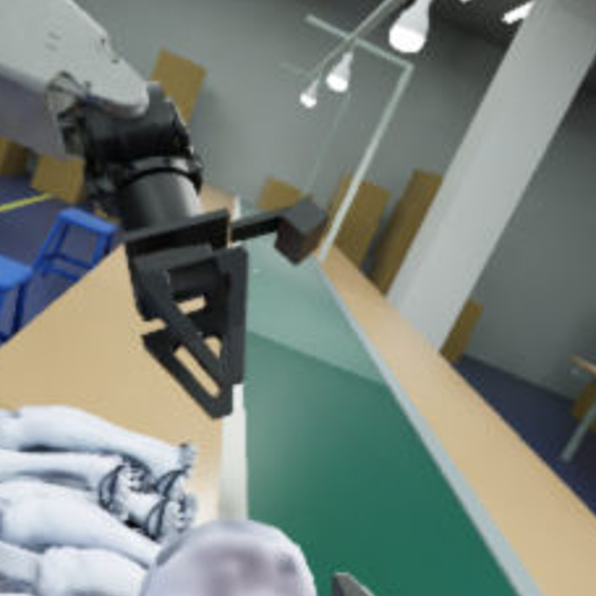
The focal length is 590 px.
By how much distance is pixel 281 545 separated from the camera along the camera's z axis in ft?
0.29

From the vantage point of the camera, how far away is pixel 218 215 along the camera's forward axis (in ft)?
1.16

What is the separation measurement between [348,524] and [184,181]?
621 mm

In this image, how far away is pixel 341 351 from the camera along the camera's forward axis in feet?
5.71

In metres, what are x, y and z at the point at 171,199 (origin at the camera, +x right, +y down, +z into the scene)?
(-0.085, -0.064, 0.381)

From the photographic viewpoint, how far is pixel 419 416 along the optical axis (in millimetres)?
1456

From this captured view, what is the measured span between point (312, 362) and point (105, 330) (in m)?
0.58

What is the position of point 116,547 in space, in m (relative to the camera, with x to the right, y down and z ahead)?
(-0.158, 0.213, 0.501)

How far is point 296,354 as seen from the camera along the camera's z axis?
1520 mm

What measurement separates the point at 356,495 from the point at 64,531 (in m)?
0.55

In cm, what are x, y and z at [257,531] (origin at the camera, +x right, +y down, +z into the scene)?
(-0.7, 3.5, 9.0)

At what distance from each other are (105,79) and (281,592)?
38.2cm

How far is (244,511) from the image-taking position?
2.474ft

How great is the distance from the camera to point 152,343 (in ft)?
1.31

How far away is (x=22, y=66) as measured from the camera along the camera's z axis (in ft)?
1.26

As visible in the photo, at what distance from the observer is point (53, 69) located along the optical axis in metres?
0.39
